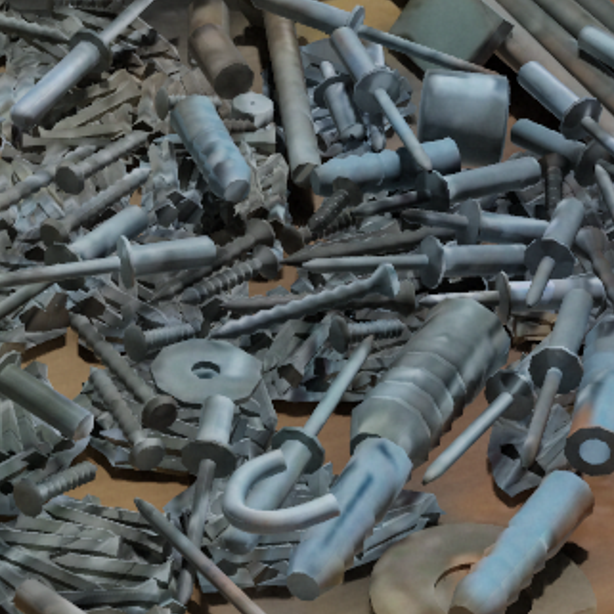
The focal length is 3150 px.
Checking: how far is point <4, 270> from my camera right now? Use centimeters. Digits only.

52.8

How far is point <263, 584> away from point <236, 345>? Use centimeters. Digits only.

5.7

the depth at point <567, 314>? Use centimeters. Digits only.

51.5

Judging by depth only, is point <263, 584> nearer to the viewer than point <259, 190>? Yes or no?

Yes

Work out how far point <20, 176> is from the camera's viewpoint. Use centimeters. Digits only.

54.6

